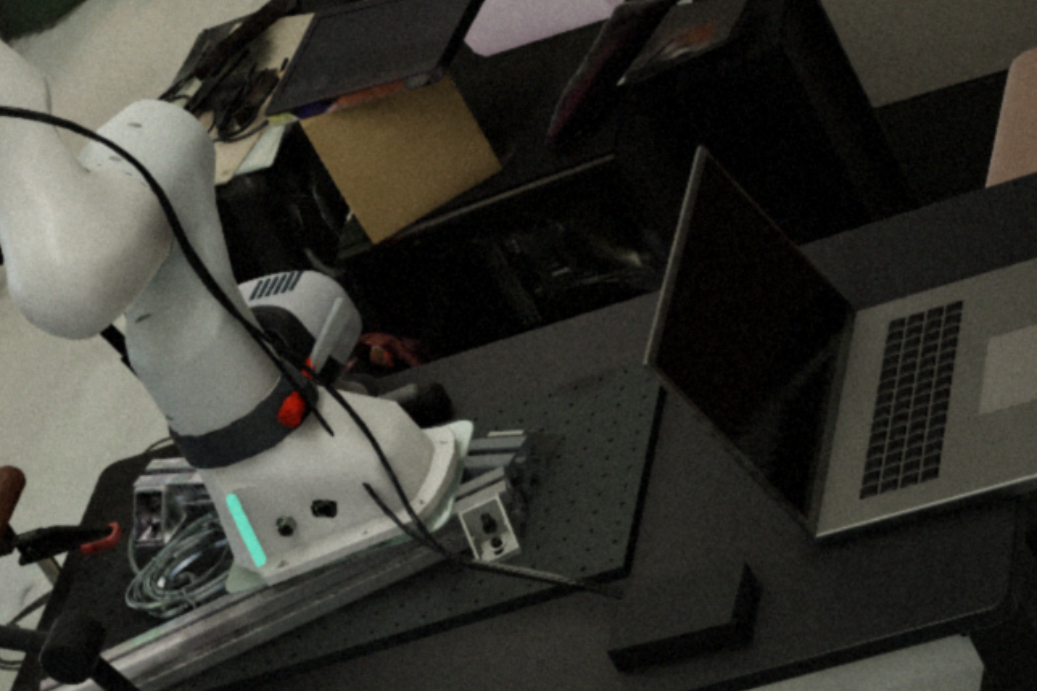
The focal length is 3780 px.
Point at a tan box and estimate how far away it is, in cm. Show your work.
Position in the image: (422, 128)
Edge pixels: (336, 183), (467, 106)
Size in pixels = sqrt((467 - 336)^2 + (183 - 106)^2) = 152 px
Real size: about 17.6 cm
Depth = focal length * real size / size in pixels = 3780 * 17.6 / 152 = 437.7 cm
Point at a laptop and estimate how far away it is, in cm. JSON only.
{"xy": [807, 379], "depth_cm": 312.3}
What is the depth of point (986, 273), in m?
3.204
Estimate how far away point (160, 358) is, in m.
3.179
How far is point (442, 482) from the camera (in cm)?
323.0
